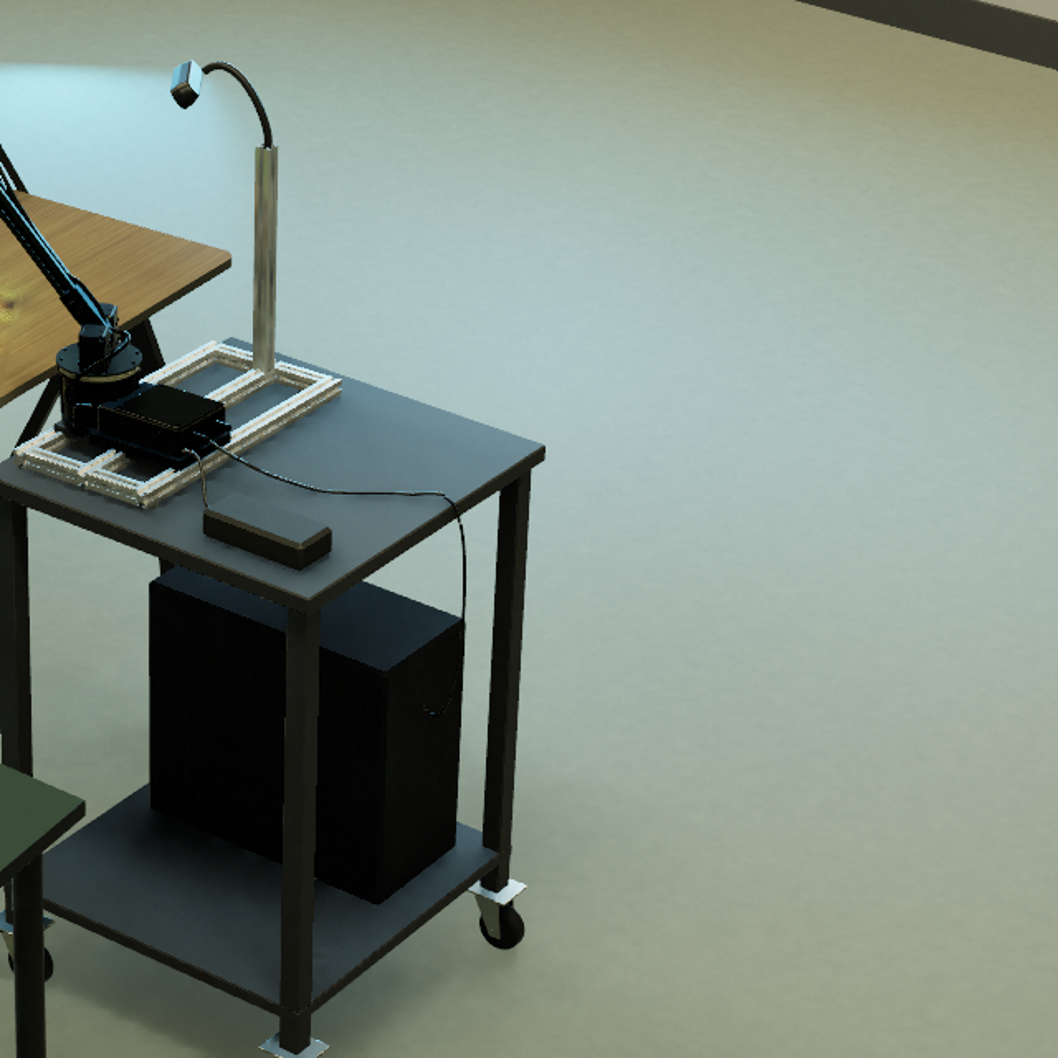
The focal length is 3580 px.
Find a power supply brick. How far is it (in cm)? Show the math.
Pixel: (260, 526)
Endpoints: (206, 508), (327, 553)
Size in the image = √((327 − 206)² + (553 − 508)²) = 129 px
Real size ≈ 14.6 cm
Distance = focal length × real size / size in the image = 3580 × 14.6 / 129 = 405.2 cm
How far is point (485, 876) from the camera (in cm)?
450.5
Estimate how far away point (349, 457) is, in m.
4.178
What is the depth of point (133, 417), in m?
4.080
